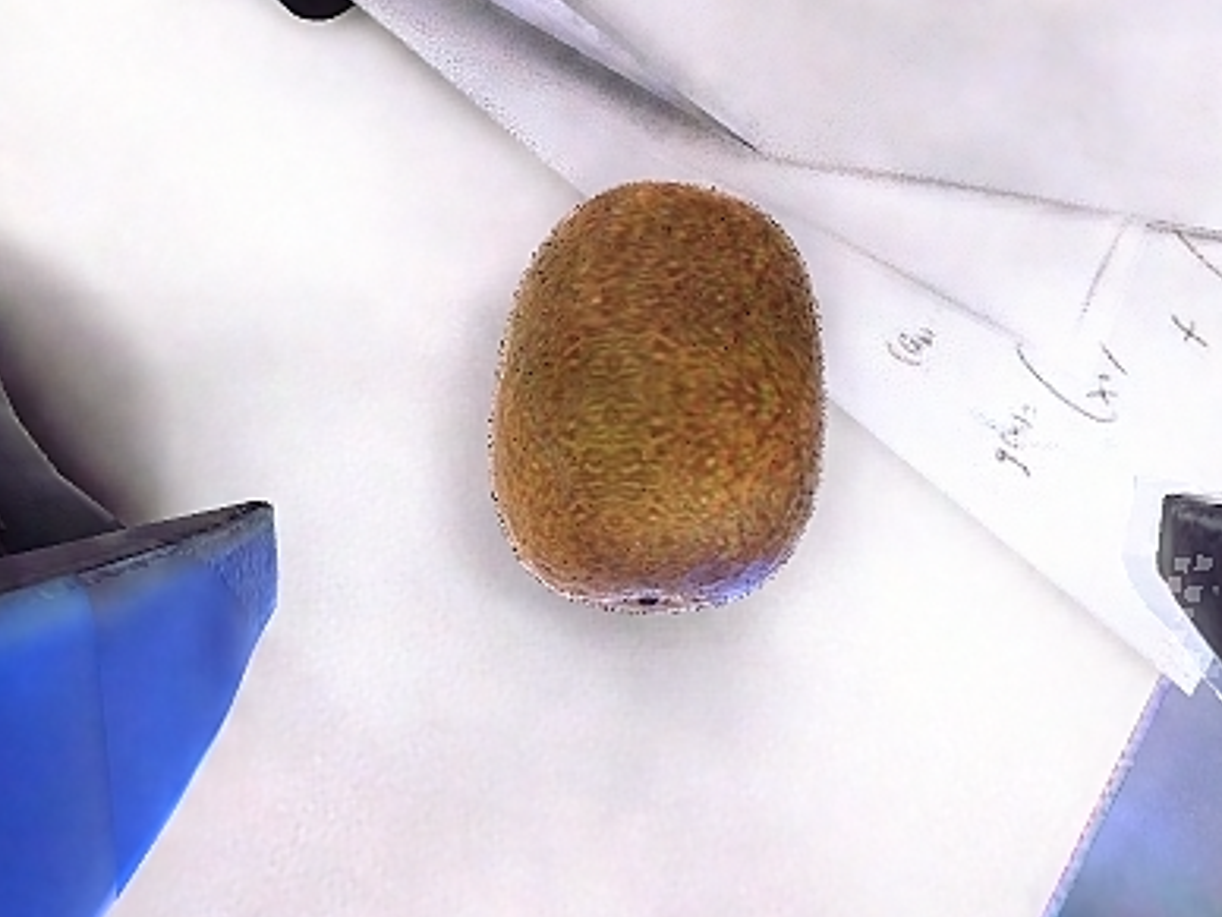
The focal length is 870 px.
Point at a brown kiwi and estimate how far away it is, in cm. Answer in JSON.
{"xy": [659, 345], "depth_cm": 11.9}
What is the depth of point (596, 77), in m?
0.196
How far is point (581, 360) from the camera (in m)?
0.122
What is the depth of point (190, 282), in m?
0.180
